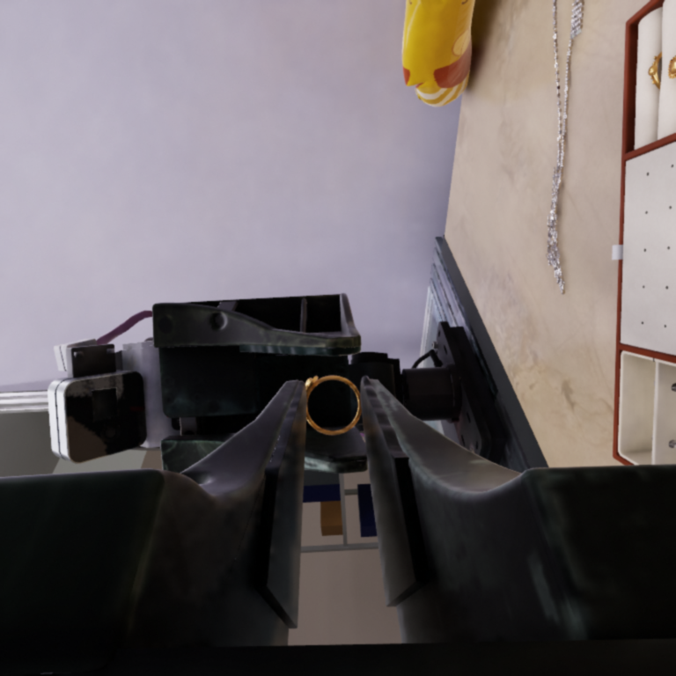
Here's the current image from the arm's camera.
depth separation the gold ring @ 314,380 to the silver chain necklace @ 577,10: 13.6 cm
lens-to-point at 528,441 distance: 39.7 cm
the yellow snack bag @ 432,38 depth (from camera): 40.6 cm
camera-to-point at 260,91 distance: 58.8 cm
